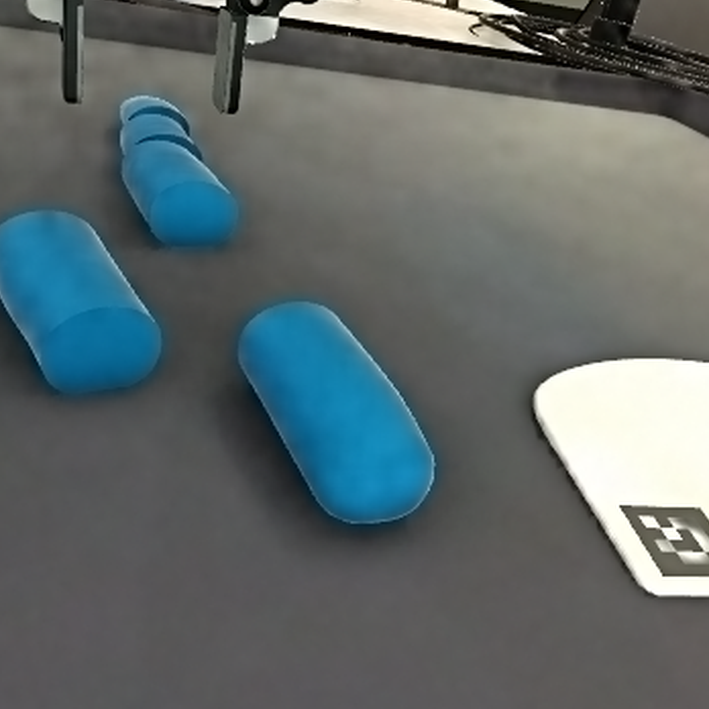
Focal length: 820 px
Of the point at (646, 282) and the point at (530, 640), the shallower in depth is the point at (530, 640).
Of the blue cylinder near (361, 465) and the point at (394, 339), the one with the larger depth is the point at (394, 339).
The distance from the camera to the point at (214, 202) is 272 millimetres.
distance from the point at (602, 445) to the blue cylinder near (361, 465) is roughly 78 millimetres
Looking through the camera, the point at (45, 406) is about 186 millimetres away.
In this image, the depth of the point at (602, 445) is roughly 209 millimetres.
